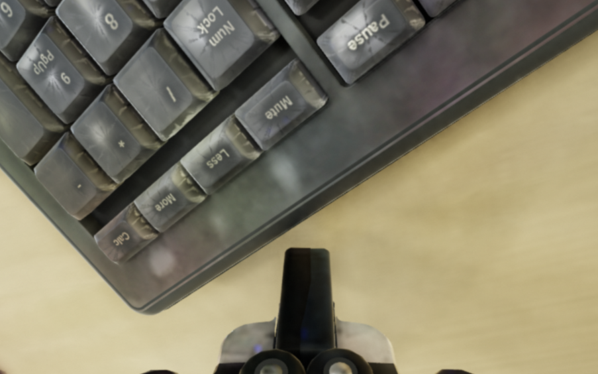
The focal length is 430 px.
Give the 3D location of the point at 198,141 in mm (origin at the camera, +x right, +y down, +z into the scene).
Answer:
(-25, -11, 105)

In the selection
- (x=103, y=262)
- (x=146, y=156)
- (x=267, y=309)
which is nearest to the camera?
(x=146, y=156)

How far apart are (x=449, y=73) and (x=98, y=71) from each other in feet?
0.251

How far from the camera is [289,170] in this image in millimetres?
96

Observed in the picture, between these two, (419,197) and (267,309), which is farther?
(267,309)

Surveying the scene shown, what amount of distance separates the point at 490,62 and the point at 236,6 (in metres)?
0.049

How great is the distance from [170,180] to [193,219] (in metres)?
0.013

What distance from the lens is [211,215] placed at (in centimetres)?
10.7

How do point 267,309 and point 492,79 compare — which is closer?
point 492,79

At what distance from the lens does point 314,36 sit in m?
0.088

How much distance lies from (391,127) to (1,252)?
16.3 cm

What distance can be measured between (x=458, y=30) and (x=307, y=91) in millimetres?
30

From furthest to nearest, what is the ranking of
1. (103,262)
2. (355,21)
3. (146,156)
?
(103,262), (146,156), (355,21)

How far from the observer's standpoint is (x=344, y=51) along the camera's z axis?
0.079 m

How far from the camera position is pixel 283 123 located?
88 millimetres

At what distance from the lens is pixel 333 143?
9.1 centimetres

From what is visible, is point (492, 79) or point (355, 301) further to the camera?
point (355, 301)

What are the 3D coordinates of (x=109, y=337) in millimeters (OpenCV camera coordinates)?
(-78, 62, 178)

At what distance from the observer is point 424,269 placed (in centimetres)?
13.1

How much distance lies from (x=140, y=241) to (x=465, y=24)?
3.52 inches

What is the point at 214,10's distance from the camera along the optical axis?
83mm

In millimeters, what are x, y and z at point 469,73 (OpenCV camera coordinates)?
(32, -21, 79)

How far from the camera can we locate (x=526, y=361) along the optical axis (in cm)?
13.8
